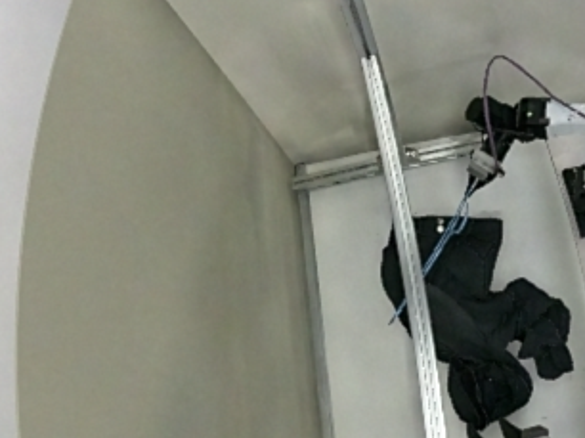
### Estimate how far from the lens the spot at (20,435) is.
0.331 metres.

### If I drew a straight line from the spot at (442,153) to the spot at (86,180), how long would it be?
0.970 metres.

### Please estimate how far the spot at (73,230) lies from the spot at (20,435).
0.229 metres.

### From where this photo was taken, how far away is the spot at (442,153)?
1.217 metres.

